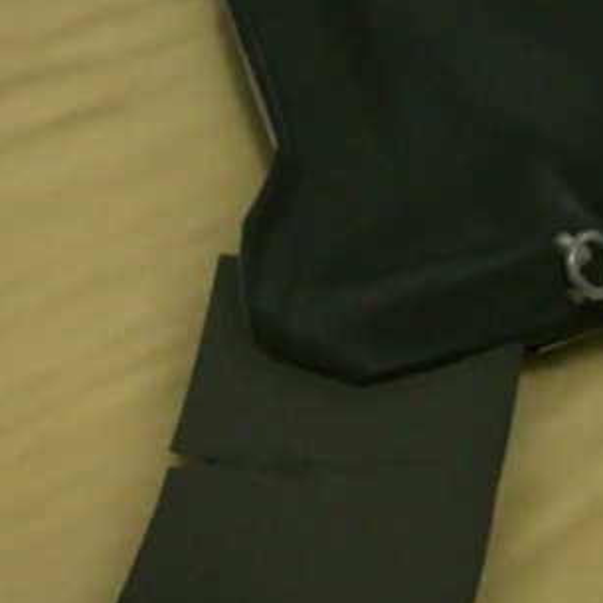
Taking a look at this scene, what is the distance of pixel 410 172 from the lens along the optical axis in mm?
167

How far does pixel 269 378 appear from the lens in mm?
158

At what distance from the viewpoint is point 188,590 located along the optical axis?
150 mm

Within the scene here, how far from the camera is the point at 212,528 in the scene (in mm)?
153

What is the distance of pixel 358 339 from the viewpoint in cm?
15.5

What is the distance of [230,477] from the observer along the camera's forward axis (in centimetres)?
15.5

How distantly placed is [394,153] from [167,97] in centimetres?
3.6

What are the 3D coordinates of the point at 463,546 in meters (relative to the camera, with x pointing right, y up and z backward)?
(0.018, -0.027, -0.150)

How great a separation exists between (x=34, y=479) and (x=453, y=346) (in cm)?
5.2

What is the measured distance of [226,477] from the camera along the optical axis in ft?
0.509

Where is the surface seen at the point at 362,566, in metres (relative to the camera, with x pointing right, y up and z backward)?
(0.007, -0.029, -0.150)

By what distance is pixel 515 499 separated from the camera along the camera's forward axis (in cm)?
16.0

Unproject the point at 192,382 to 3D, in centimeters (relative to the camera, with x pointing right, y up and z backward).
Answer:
(-1.3, -0.9, -15.8)

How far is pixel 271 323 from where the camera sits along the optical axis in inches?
6.09
